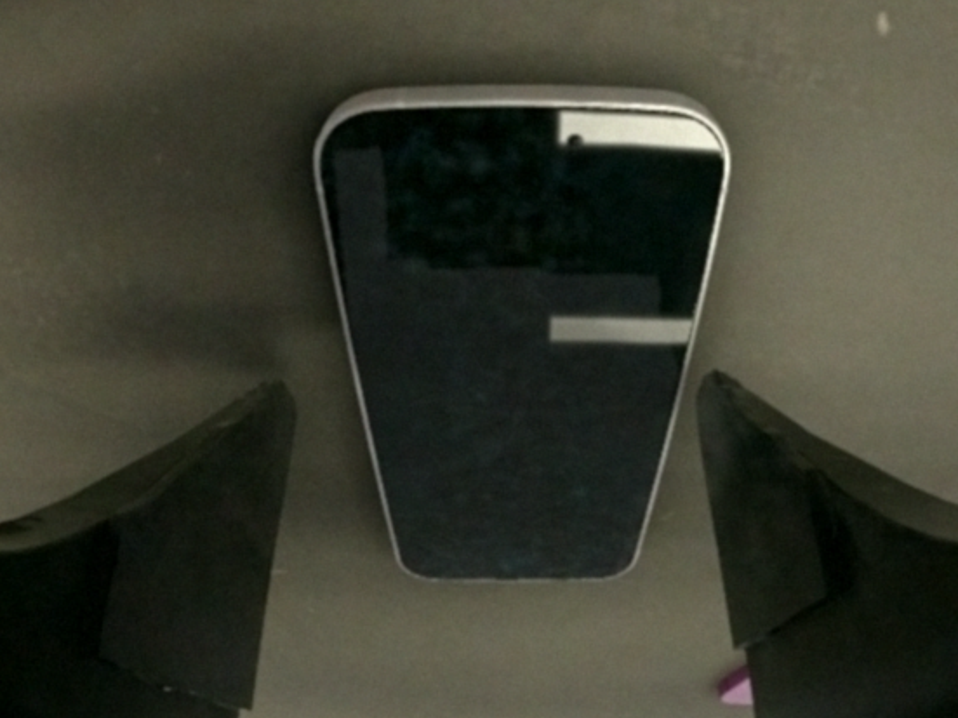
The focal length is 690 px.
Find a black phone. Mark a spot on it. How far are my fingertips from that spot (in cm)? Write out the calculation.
Where the fingertips would meet: at (488, 364), depth ~ 13.9 cm
Black phone: at (451, 263), depth ~ 12.3 cm
Forward = object depth - fingertip depth = 12.3 - 13.9 = -1.6 cm
Right of the fingertips ~ -0.6 cm
Down from the fingertips ~ -1.7 cm
Distance = sqrt(forward**2 + right**2 + down**2) = sqrt((-1.6)**2 + (-0.6)**2 + (-1.7)**2) = 2.4 cm
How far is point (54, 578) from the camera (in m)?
0.066
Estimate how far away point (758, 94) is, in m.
0.109
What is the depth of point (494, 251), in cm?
12.1
